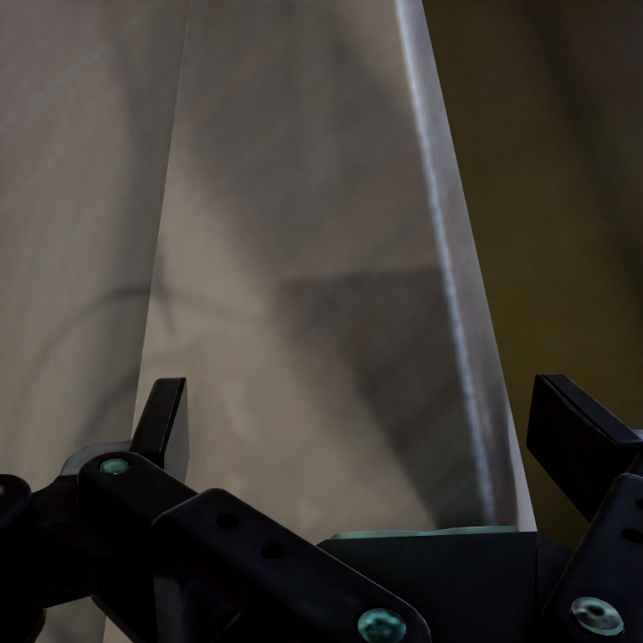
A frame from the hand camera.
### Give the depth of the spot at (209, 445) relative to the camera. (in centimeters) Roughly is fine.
16 centimeters

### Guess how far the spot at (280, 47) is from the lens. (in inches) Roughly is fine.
9 inches

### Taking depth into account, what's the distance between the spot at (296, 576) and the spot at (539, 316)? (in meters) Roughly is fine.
0.52 meters

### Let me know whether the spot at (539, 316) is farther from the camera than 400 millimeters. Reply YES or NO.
YES

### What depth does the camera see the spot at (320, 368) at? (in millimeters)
155 millimeters

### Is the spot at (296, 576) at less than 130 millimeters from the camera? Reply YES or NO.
YES

